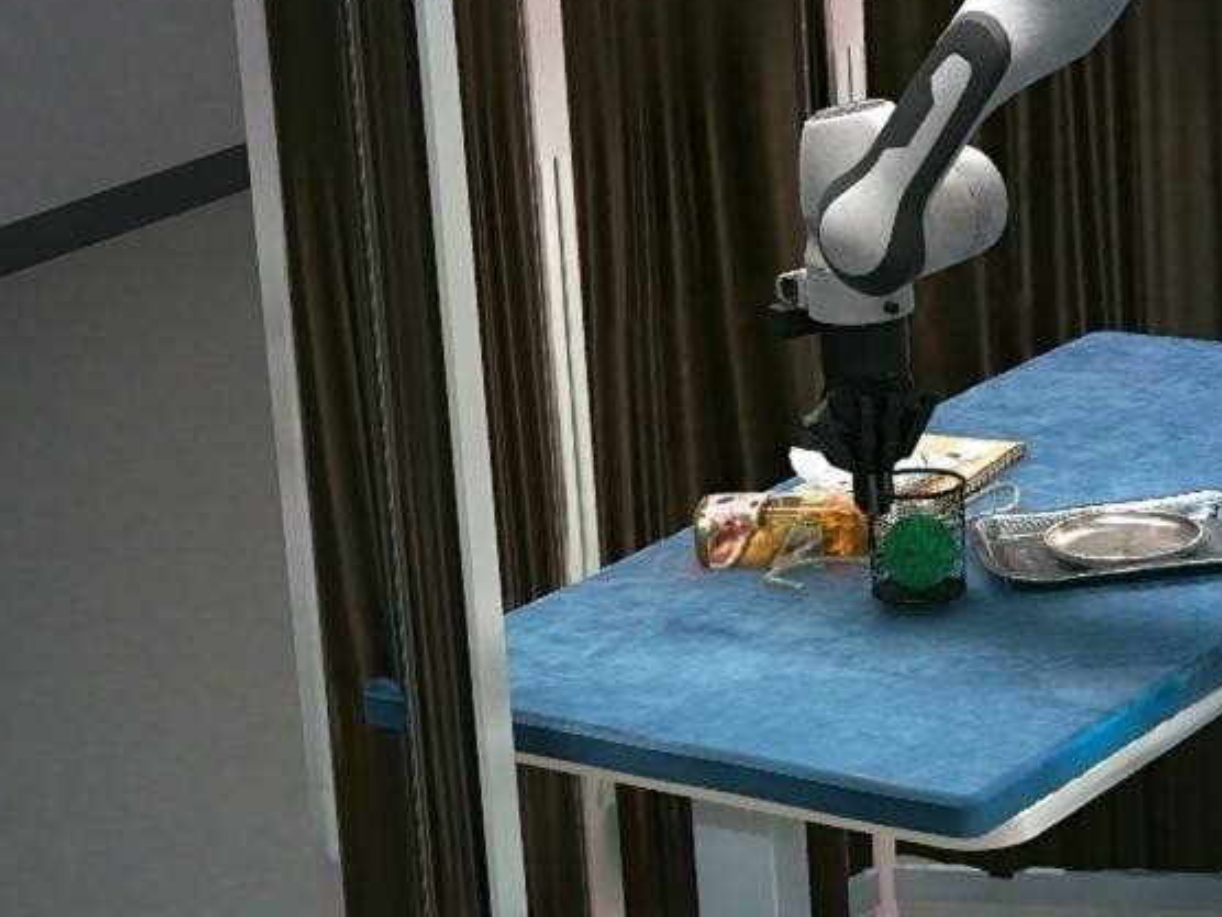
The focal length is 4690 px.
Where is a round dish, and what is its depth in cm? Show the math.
Position in the image: (1154, 542)
Edges: (1044, 538), (1199, 538)
Apparent size = 1199 − 1044 = 155 px
Real size ≈ 13.9 cm
Depth = focal length × real size / apparent size = 4690 × 13.9 / 155 = 420.6 cm
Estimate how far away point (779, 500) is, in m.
4.091
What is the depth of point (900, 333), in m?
3.883
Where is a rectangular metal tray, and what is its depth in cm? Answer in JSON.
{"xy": [996, 542], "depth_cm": 412.4}
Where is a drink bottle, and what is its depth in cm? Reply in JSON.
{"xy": [827, 526], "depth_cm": 406.8}
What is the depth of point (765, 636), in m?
3.923
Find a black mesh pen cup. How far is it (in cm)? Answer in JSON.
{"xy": [959, 586], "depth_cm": 396.2}
